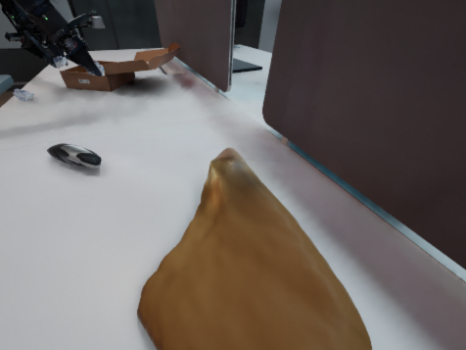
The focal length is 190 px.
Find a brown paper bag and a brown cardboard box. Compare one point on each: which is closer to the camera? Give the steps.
Brown paper bag: pixel (227, 272), depth ≈ 17.1 cm
Brown cardboard box: pixel (116, 77), depth ≈ 72.4 cm
Compare the depths: 17.1 < 72.4
Answer: brown paper bag
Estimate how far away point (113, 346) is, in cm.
17.3
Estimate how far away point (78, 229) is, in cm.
26.5
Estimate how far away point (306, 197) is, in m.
0.32
